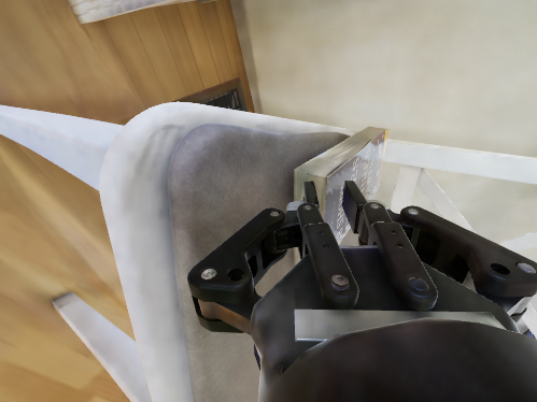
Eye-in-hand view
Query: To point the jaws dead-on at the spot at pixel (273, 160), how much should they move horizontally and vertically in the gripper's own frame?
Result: 40mm left; 18mm up
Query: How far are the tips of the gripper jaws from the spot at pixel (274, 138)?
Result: 59mm
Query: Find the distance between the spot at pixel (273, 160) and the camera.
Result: 183mm
